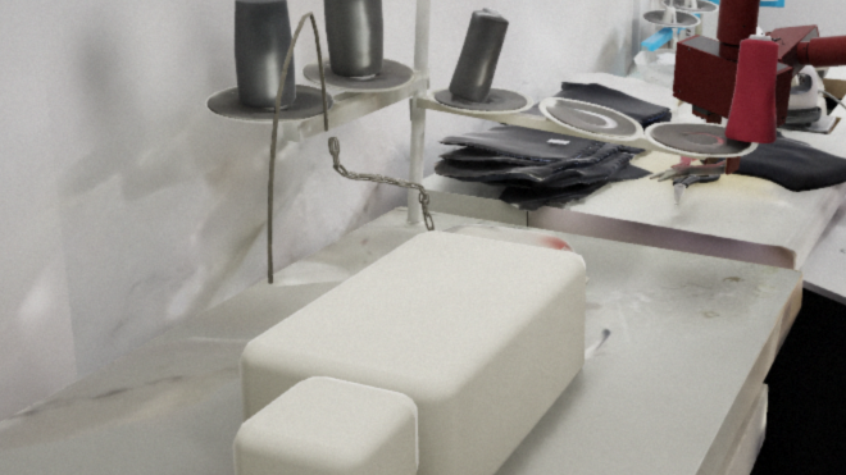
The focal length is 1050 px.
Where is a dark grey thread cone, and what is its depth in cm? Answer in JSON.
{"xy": [474, 67], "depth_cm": 119.2}
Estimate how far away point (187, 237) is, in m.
1.087
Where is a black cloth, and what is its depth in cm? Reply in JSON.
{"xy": [795, 172], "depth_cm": 147.7}
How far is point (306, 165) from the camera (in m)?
1.263
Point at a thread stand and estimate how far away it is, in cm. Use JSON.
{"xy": [573, 118], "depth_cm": 116.3}
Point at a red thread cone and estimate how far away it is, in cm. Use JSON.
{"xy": [756, 118], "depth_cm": 110.1}
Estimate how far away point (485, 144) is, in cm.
140.6
